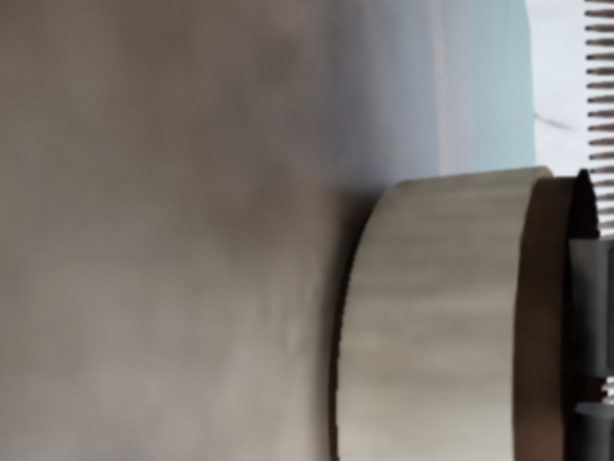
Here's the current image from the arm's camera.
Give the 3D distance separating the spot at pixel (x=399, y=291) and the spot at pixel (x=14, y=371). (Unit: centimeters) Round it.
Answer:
7 centimeters.
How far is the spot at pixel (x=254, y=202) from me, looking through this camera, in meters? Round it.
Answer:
0.12 meters.
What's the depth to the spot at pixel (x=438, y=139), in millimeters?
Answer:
216 millimeters.
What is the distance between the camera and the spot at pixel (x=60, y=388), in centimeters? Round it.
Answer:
8 centimeters.
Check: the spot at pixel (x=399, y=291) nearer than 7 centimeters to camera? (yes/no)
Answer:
No.
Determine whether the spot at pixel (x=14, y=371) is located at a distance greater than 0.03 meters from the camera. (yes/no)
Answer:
Yes.
